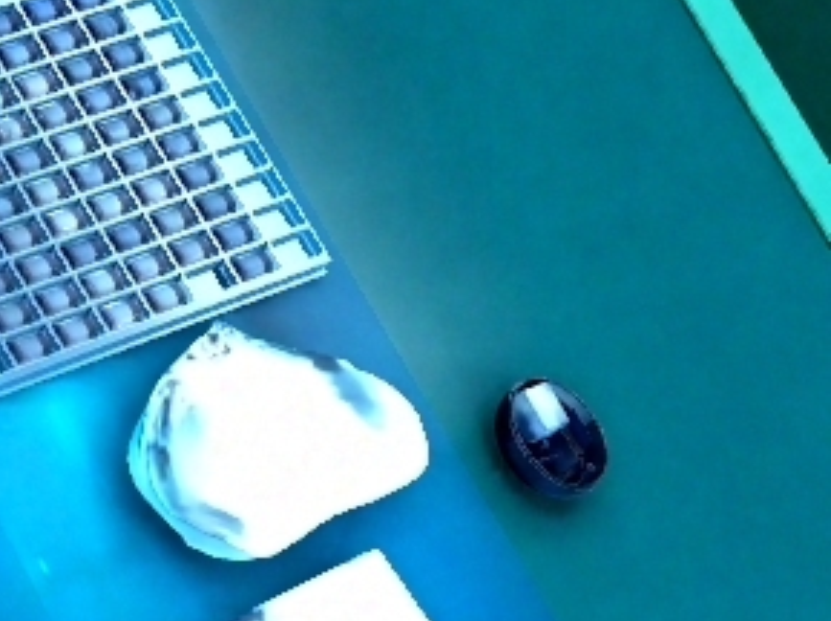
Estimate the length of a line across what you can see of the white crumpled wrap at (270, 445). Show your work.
Actual size ≈ 10.1 cm
Edges: (181, 356), (339, 514)
Apparent size = √((339 − 181)² + (514 − 356)²) = 223 px
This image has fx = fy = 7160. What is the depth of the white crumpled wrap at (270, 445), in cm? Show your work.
Depth = focal length × actual size / apparent size = 7160 × 10.1 / 223 = 324.3 cm
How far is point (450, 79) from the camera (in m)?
3.495
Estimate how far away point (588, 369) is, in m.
3.447
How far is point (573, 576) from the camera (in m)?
3.361
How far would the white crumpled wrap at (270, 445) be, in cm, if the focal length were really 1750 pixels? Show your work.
Depth = focal length × actual size / apparent size = 1750 × 10.1 / 223 = 79.3 cm
